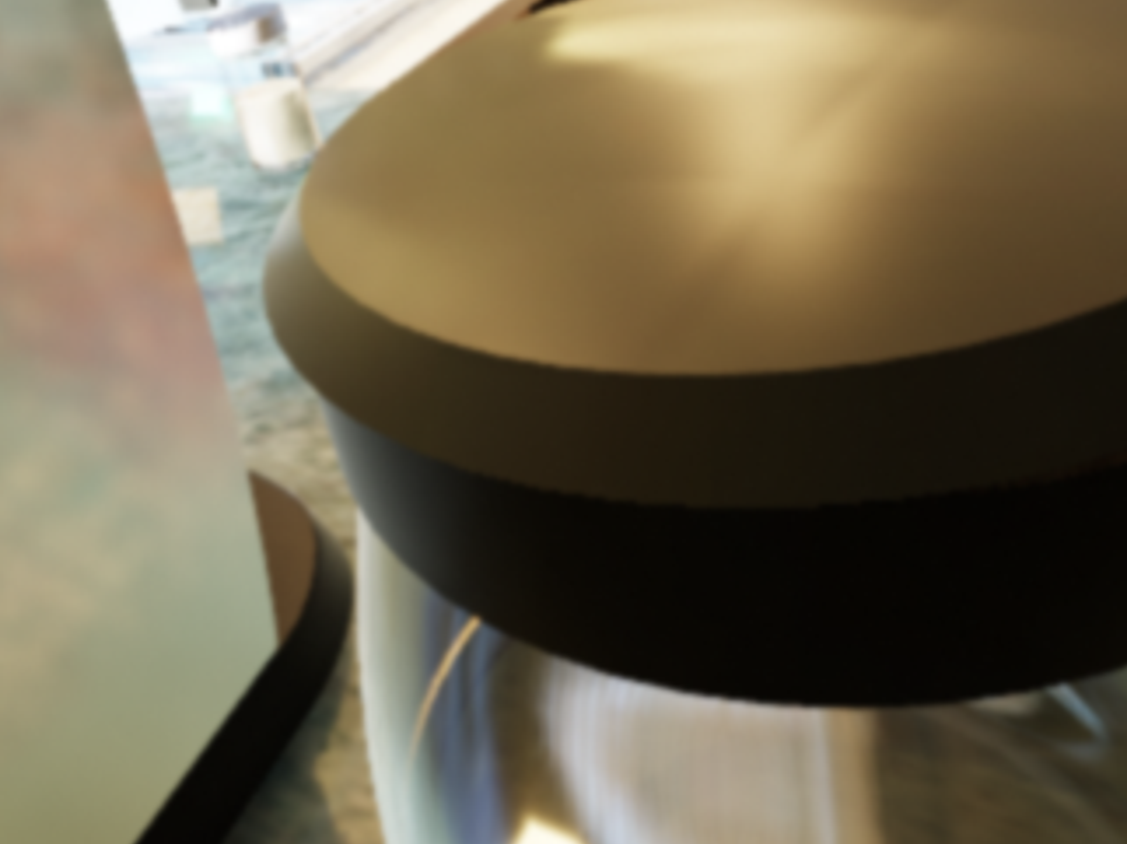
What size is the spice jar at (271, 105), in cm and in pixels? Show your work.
Real size: about 7.5 cm
Edges: (253, 49), (293, 171)
Apparent size = sqrt((293 - 253)^2 + (171 - 49)^2) = 128 px
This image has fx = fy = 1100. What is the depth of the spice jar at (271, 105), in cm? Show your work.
Distance from the camera = focal length * real size / apparent size = 1100 * 7.5 / 128 = 64.5 cm
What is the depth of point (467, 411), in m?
0.098
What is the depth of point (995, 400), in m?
0.084
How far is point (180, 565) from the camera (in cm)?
25.3
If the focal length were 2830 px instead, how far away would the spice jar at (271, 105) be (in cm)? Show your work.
Distance from the camera = focal length * real size / apparent size = 2830 * 7.5 / 128 = 165.8 cm
